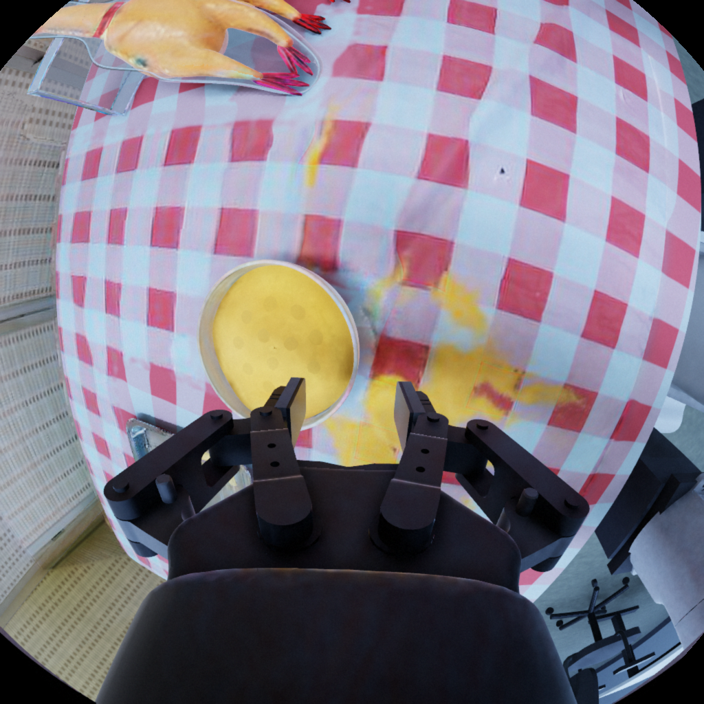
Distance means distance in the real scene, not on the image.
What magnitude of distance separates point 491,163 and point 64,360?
0.585 meters

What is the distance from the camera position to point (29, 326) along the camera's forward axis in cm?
37.8

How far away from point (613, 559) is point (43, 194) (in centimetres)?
114.9

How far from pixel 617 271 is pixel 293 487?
0.273 metres

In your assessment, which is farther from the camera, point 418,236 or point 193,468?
point 418,236

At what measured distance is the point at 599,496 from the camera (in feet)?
0.776

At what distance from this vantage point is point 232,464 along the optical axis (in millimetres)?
108

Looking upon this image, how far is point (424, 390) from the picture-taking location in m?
0.240

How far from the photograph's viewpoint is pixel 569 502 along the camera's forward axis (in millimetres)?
62

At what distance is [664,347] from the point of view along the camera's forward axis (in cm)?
18.4

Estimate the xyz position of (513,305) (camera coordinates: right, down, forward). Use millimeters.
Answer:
(120, -34, 208)

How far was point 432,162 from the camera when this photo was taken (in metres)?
0.189

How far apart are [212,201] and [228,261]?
0.186ft

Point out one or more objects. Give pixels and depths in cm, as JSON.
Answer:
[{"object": "beige bowl", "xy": [216, 379], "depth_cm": 21.4}]

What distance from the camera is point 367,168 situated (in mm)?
199

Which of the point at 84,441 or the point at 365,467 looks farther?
the point at 84,441

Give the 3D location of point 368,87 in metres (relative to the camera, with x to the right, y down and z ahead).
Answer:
(0.013, -0.203, 0.178)

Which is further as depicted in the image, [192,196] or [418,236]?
[192,196]
